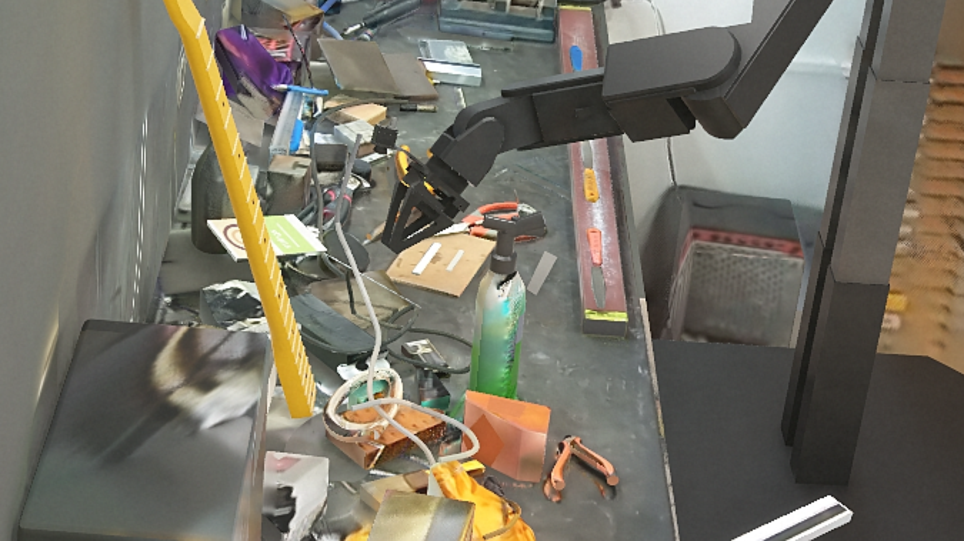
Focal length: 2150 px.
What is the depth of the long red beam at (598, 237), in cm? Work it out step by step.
True span ≈ 5.7 cm
Opposite edges: (575, 240), (618, 236)
Span in the image = √((618 − 575)² + (240 − 236)²) = 43 px
Depth = focal length × true span / span in the image = 2150 × 5.7 / 43 = 285.0 cm
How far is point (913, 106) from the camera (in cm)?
289.7
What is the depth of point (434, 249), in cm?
272.7
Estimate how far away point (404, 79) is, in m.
3.122
